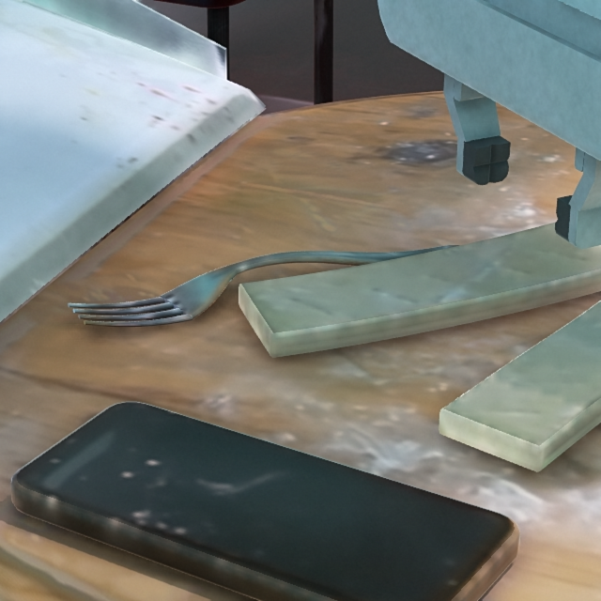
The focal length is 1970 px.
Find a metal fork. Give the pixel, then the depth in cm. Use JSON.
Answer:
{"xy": [205, 293], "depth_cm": 80.4}

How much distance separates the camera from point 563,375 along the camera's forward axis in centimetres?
73.5

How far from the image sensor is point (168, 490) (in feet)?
2.157

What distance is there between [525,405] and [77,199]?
25.3cm

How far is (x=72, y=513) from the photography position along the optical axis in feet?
2.123

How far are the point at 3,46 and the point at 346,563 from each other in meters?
0.451

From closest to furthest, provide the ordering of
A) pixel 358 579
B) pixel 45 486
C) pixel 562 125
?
pixel 358 579, pixel 45 486, pixel 562 125

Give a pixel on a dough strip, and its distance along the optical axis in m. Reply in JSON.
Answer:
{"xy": [321, 303], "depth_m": 0.786}

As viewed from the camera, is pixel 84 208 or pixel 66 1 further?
pixel 66 1

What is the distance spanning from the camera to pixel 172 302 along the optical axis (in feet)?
2.640

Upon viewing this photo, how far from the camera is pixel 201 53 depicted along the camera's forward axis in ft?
3.338

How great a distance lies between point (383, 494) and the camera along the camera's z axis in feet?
2.156

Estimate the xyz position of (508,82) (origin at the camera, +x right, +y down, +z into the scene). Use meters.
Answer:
(0.083, -0.087, 0.788)

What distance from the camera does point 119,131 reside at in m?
0.936

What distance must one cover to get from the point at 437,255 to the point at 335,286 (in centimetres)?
5.4

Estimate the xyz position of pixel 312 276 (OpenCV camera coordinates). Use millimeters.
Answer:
(5, -10, 809)

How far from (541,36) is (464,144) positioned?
0.093 metres

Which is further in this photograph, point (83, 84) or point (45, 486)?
point (83, 84)

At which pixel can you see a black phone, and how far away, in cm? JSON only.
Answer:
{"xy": [245, 485], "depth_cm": 66.1}

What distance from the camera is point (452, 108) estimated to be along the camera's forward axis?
846 millimetres
